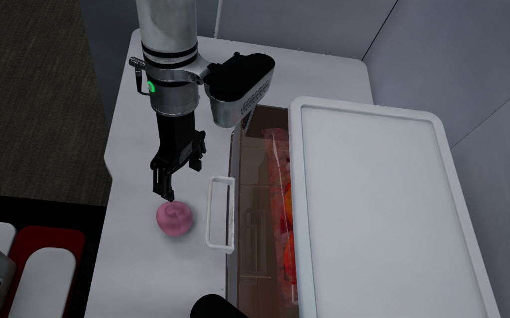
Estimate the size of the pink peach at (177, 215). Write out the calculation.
Actual size ≈ 6.3 cm
Edges: (158, 225), (191, 209)
Apparent size = √((191 − 158)² + (225 − 209)²) = 37 px
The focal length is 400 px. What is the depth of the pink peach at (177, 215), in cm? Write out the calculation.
Distance = focal length × actual size ÷ apparent size = 400 × 6.3 ÷ 37 = 68.1 cm
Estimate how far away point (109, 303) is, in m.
0.652
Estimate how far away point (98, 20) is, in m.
1.116
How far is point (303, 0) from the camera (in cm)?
91.1
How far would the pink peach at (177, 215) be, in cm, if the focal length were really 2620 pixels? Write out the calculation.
Distance = focal length × actual size ÷ apparent size = 2620 × 6.3 ÷ 37 = 446.1 cm
